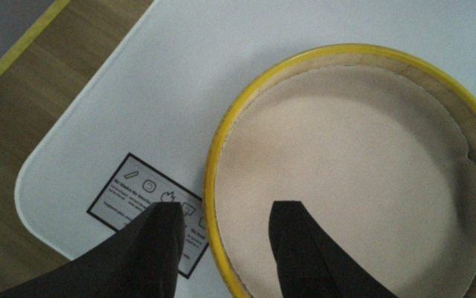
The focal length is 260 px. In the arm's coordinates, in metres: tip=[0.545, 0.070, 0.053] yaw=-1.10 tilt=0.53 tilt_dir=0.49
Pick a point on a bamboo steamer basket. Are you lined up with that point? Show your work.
Bamboo steamer basket: at (451, 98)
Going straight down, the gripper lands at: (225, 210)
Offset right in the image: about 0.165 m
Offset up in the image: about 0.080 m
Image right, in the arm's axes = (cos(yaw), sin(yaw)) = (cos(-1.10), sin(-1.10)) = (0.454, -0.891)
Image up, in the arm's axes = (-sin(yaw), cos(yaw)) = (0.891, 0.454)
Move = offset right * image right + offset up * image up = 0.165 * (0.454, -0.891) + 0.080 * (0.891, 0.454) = (0.146, -0.111) m
Goal = tip + move = (0.545, 0.070) + (0.146, -0.111) = (0.691, -0.041) m
Length of the move = sqrt(0.146^2 + (-0.111)^2) = 0.183 m
Lined up (within 0.02 m)? 0.183 >= 0.02, so no
